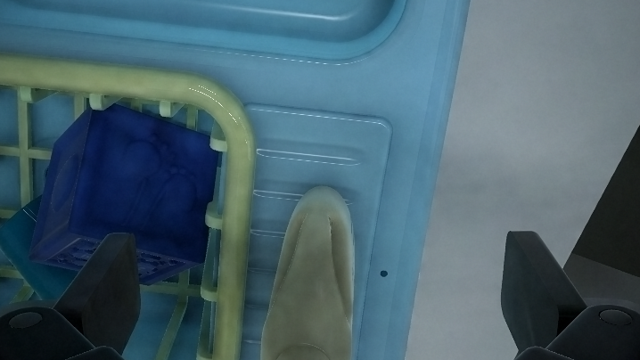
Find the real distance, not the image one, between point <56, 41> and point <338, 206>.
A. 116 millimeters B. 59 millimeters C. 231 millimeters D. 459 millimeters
A
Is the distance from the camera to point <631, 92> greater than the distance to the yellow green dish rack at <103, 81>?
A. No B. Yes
B
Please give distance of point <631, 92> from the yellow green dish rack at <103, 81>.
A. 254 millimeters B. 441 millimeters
A
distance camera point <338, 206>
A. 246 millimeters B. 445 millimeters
A
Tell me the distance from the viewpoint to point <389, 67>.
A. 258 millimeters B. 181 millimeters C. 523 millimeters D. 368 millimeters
A
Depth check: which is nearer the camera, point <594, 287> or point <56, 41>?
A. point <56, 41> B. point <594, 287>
A
